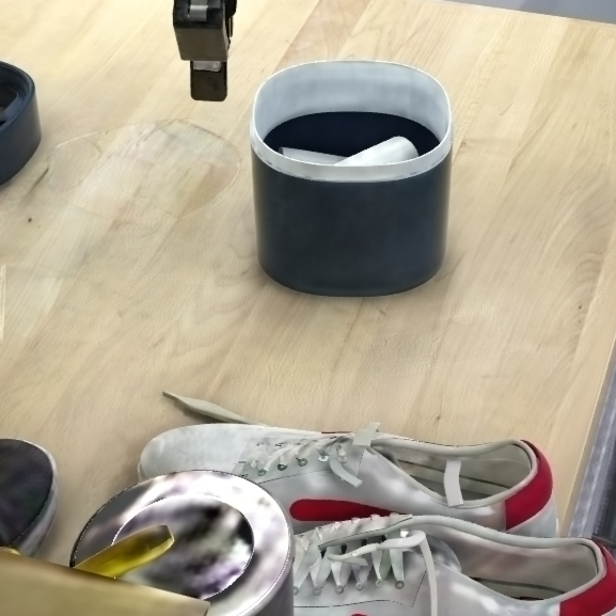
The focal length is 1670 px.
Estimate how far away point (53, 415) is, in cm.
102.1
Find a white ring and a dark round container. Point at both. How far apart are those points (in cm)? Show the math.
White ring: pixel (297, 90), depth: about 114.8 cm
Dark round container: pixel (310, 233), depth: about 107.6 cm
Difference across the image: about 10.1 cm
Depth difference = 114.8 - 107.6 = 7.2 cm
Straight-line distance = sqrt(difference across the image^2 + depth difference^2) = sqrt(10.1^2 + 7.2^2) = 12.4 cm
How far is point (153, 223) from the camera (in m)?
1.177
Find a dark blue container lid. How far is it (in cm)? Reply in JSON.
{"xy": [18, 127], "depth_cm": 121.7}
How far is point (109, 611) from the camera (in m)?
0.467
